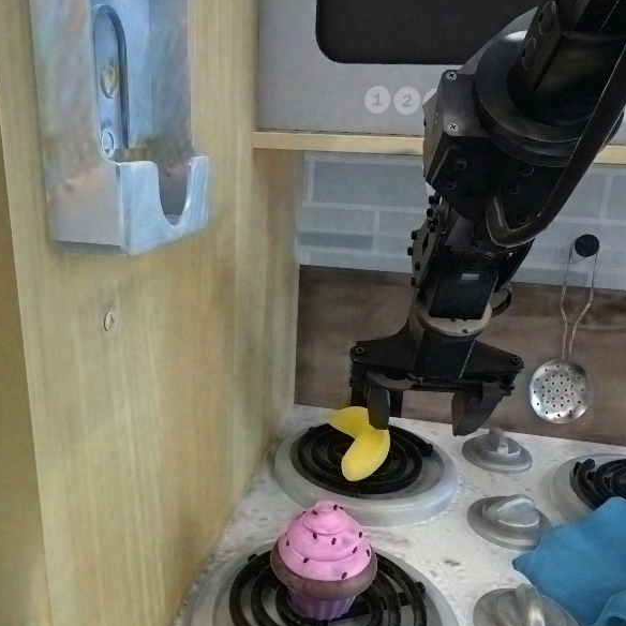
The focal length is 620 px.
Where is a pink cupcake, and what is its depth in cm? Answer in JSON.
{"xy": [327, 572], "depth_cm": 28.1}
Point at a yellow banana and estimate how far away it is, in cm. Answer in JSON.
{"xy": [364, 449], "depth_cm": 41.7}
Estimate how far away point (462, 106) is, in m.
0.214
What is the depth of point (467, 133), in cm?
21.0
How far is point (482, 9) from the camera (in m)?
0.325
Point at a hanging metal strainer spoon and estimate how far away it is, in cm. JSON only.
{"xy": [559, 410], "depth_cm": 51.0}
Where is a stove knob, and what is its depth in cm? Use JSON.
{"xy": [521, 621], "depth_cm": 31.3}
